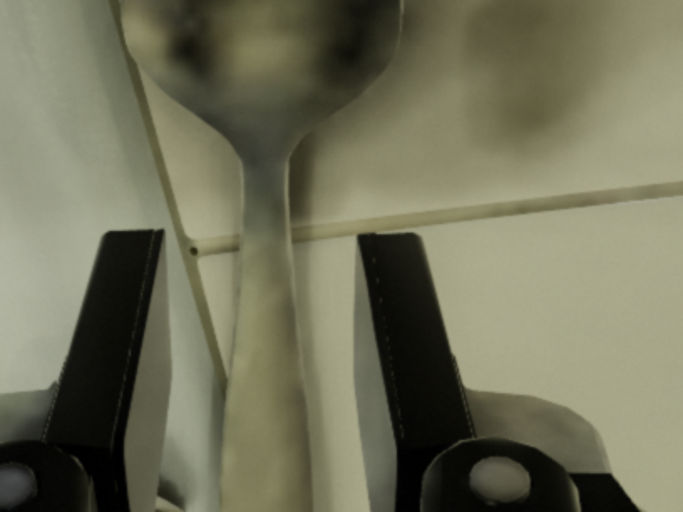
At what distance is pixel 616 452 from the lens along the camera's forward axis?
7.92 inches

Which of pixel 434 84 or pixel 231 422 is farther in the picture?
pixel 231 422

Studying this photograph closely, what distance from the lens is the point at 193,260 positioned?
0.560 ft

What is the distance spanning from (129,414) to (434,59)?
0.218ft

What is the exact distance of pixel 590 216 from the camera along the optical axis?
0.167 metres

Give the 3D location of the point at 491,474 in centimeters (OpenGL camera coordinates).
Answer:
(1.1, -1.7, -9.3)

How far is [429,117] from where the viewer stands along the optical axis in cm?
15.5

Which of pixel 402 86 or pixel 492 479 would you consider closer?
pixel 492 479

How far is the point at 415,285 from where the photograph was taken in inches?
4.76

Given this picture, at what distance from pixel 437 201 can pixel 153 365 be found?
58 millimetres

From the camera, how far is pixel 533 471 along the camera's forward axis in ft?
0.309

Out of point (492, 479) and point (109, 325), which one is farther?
point (109, 325)

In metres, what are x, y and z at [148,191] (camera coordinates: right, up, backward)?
(-0.028, 0.009, -0.167)

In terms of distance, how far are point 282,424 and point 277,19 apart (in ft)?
0.271

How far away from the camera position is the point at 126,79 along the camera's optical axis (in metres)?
0.154

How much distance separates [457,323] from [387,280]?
2.38 inches

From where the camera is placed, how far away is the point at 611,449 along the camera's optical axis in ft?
0.658
